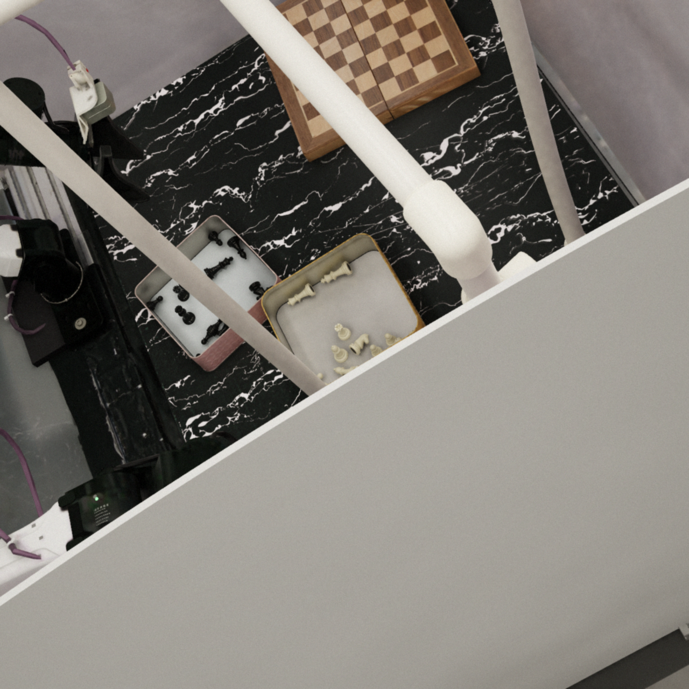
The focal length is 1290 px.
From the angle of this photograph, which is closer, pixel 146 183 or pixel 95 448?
pixel 95 448

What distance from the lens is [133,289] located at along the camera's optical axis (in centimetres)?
195.9

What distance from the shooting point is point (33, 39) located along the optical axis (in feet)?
6.475

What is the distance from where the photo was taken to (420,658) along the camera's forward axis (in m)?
1.159

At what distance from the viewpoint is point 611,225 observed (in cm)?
70.2

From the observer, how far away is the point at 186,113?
80.90 inches

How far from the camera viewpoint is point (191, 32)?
6.783 ft

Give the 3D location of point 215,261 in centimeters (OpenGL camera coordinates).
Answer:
(-19.3, 12.3, -191.9)

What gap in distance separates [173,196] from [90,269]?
0.174 m

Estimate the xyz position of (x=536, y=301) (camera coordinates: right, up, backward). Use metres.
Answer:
(0.109, 0.024, -0.734)

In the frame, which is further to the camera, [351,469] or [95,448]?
[95,448]

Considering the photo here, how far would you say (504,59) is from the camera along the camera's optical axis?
1885mm

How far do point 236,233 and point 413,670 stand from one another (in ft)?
2.815

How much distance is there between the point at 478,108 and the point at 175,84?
52.4cm

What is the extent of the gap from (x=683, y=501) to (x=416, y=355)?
1.500 ft

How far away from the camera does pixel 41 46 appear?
6.523ft

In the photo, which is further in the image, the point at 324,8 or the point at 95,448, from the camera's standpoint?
the point at 324,8
